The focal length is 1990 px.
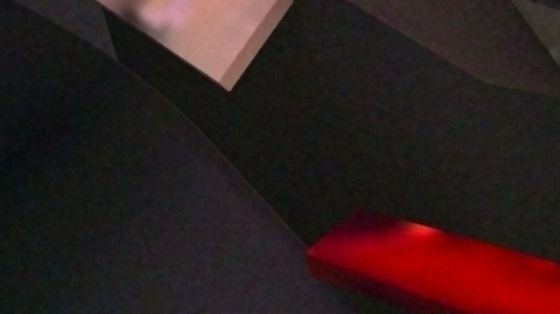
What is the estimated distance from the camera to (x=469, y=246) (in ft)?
2.292

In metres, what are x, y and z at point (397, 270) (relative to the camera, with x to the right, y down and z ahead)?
(0.041, 0.040, 0.697)

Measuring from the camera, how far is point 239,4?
87.9 cm

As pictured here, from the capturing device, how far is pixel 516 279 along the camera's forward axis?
68.8 centimetres

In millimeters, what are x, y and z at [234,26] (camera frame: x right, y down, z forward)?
(-20, -58, 877)

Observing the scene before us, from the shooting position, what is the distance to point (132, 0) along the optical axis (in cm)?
89.9

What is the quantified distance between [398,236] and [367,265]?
0.016 m

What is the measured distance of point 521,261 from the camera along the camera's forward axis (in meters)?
0.692

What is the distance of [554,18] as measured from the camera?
2.645 ft

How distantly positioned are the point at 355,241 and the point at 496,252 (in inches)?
1.98

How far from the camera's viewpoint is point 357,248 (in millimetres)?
705

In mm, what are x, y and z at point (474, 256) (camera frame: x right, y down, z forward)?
(68, 35, 696)

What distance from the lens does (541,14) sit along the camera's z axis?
2.680 feet

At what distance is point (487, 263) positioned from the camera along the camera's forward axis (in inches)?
27.30
